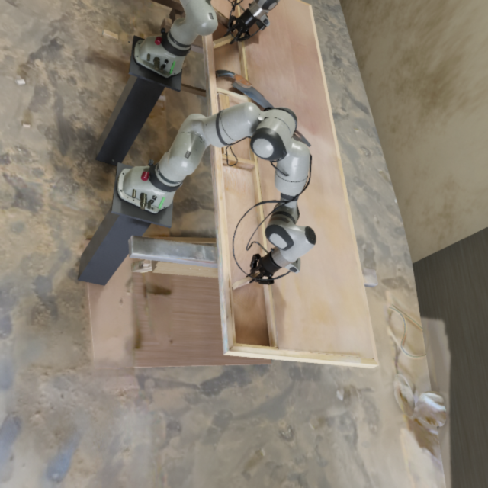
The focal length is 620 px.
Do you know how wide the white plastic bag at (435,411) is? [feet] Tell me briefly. I'd estimate 0.6 feet.
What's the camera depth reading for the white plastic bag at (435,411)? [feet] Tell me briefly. The white plastic bag at (435,411) sits about 11.4 feet away.
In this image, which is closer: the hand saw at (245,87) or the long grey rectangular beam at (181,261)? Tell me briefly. The long grey rectangular beam is the nearer one.
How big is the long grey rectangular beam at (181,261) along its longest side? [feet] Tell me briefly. Roughly 1.2 feet.
